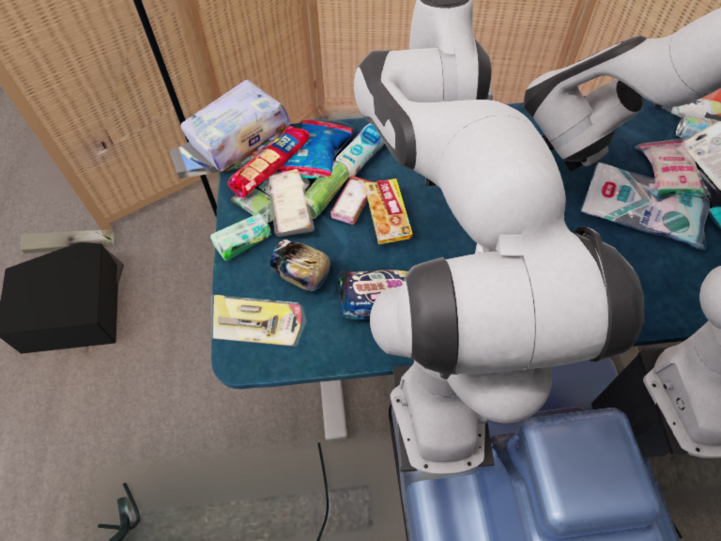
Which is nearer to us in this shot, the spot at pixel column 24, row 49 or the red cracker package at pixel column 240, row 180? the red cracker package at pixel column 240, row 180
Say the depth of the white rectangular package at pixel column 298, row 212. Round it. 1.3 m
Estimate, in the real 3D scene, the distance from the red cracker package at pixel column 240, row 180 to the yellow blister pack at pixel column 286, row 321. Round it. 0.4 m
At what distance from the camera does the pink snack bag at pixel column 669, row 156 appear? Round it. 1.4 m
